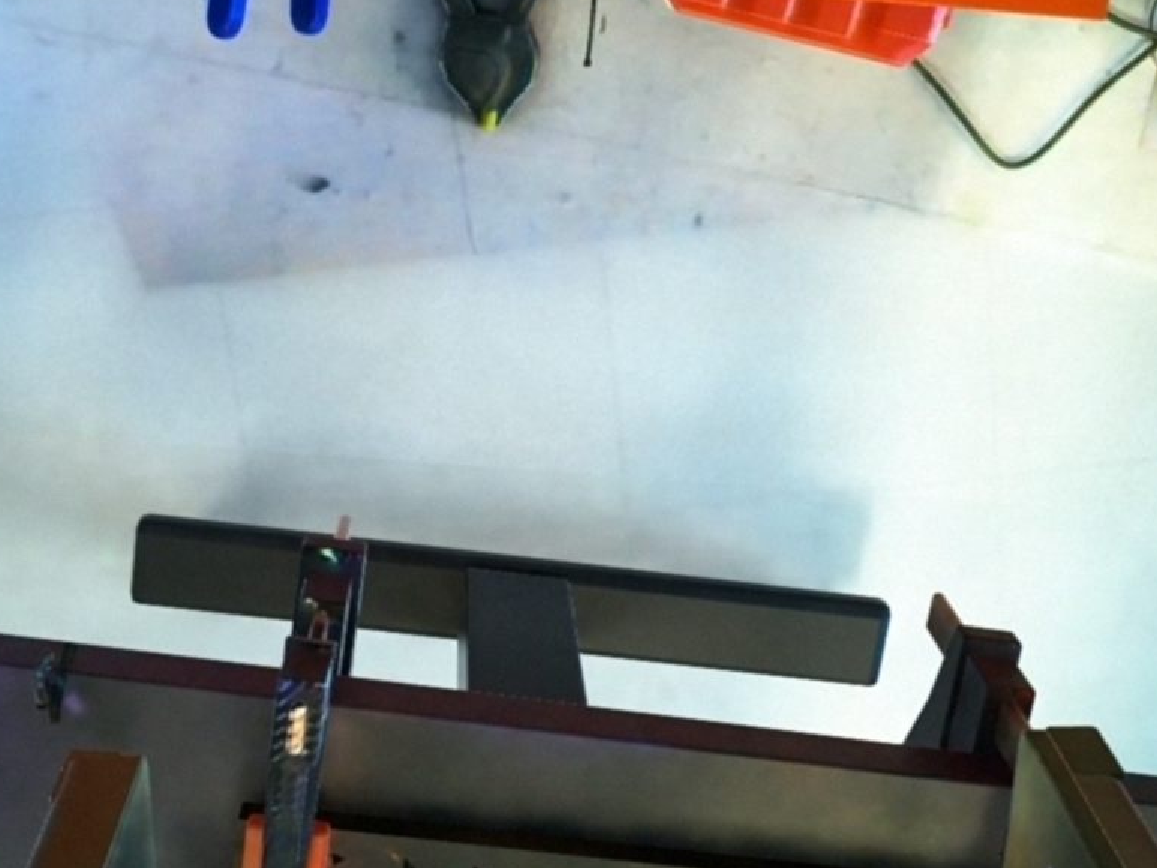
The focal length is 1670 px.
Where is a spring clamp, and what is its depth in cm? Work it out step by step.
Pixel: (489, 89)
Edges: (440, 44), (536, 52)
Apparent span = √((536 - 440)² + (52 - 44)²) = 96 px
Real span ≈ 7.3 cm
Depth = focal length · real span / apparent span = 1670 · 7.3 / 96 = 127.0 cm
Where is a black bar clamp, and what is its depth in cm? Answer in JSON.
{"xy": [316, 622], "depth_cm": 61.8}
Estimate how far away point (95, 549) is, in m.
1.378
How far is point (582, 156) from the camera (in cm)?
130.5
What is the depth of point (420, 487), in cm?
136.8
